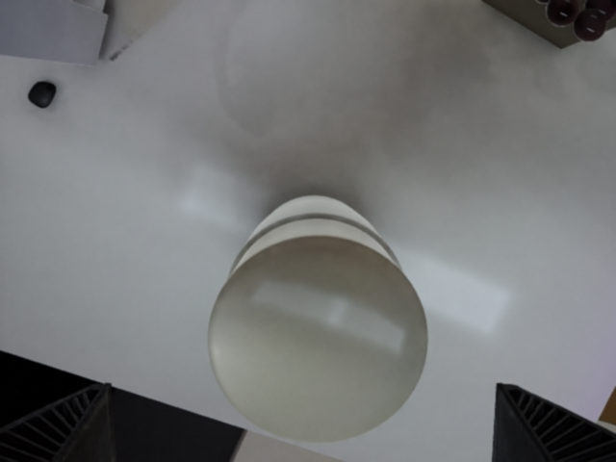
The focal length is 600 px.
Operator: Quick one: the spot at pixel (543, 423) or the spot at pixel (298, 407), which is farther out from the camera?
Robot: The spot at pixel (298, 407)
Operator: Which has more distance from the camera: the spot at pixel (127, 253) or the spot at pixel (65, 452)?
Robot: The spot at pixel (127, 253)
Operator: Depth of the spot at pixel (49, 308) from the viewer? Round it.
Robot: About 0.36 metres
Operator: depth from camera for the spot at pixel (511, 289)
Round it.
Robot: About 0.36 metres
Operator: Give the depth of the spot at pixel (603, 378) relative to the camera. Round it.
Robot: About 0.37 metres
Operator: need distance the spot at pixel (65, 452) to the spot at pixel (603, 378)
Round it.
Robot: About 0.34 metres
